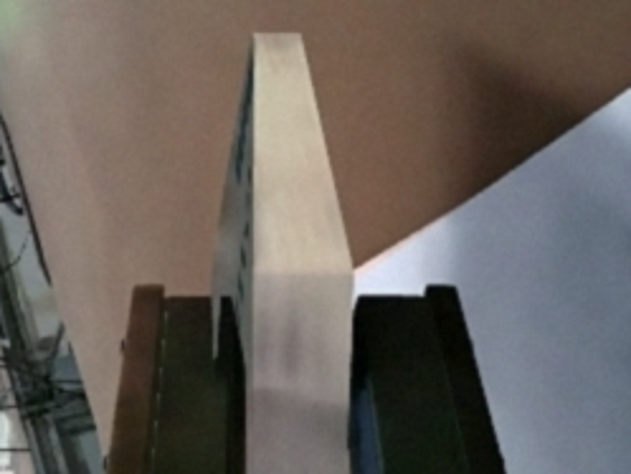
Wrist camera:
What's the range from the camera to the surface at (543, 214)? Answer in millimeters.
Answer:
287
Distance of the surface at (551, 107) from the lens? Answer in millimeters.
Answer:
285
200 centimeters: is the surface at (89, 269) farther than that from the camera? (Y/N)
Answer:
N
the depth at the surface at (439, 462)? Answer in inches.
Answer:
5.0
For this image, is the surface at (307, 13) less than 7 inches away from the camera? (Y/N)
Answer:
N
